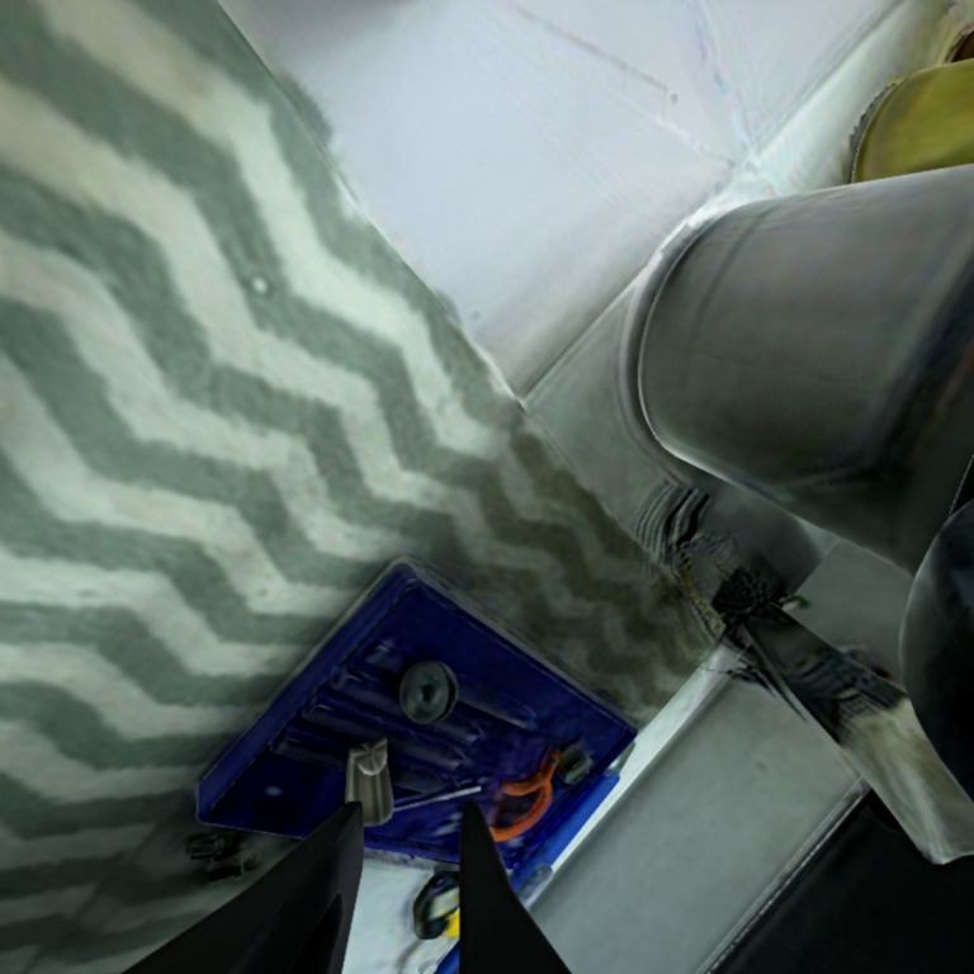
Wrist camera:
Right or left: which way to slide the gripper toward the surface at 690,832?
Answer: My answer: right.
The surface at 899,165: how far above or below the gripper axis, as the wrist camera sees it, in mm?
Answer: Offset is 152 mm up.
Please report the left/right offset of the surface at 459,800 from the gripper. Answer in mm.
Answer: Roughly 7 mm to the right for the surface at 459,800.
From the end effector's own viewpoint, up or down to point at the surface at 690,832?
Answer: Down, toward the surface at 690,832.
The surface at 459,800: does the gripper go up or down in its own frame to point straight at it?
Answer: In gripper coordinates, pointing straight at the surface at 459,800 requires the gripper to move down.
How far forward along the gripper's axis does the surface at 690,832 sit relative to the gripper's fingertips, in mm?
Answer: The surface at 690,832: 95 mm.
